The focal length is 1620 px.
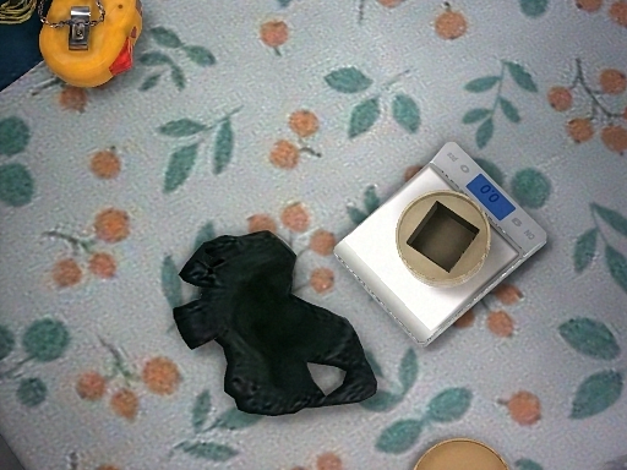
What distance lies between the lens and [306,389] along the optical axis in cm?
115.7

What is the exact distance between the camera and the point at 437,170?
3.930 feet

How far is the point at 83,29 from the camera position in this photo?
1.23m

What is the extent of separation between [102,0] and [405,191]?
27.6 cm

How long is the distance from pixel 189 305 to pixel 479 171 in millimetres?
236

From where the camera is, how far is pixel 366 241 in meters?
1.19

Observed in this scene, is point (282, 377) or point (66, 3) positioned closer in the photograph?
point (282, 377)

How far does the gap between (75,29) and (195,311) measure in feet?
0.78

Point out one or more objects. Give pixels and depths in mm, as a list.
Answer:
- black crumpled cloth [260, 342]: 1177 mm
- round tub [439, 233]: 1180 mm
- yellow tape measure [98, 45]: 1226 mm

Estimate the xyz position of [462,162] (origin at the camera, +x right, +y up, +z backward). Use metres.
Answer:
(0.111, 0.054, -1.203)

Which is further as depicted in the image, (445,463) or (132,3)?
(132,3)

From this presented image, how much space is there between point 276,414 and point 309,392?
0.100 feet

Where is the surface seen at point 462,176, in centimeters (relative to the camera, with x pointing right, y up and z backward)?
(11.0, 4.3, -120.0)

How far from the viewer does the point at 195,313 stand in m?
1.18

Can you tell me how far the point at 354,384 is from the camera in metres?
1.16

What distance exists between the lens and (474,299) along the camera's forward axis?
1.17 meters

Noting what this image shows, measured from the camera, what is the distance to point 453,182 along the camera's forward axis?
1200mm
